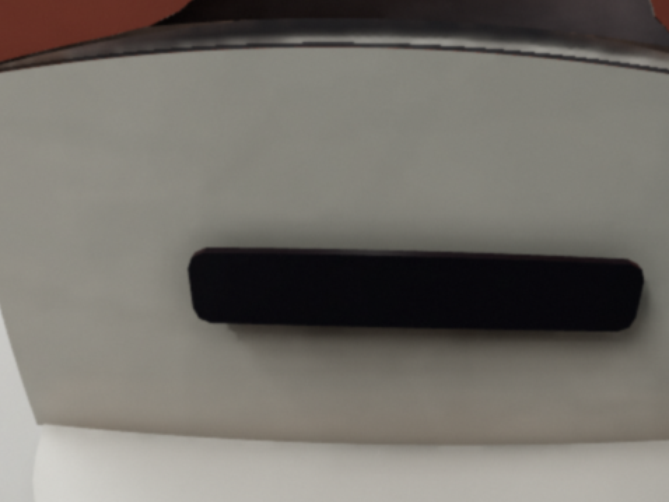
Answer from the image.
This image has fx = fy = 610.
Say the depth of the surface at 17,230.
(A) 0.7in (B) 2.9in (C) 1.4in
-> B
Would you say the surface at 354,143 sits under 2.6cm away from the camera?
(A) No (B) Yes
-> A
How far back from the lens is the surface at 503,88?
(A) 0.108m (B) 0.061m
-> B
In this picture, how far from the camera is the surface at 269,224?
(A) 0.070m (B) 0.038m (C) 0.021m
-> A
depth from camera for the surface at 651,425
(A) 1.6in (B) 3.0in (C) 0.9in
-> B
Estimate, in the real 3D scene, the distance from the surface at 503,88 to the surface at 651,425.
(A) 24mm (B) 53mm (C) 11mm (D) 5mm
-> B
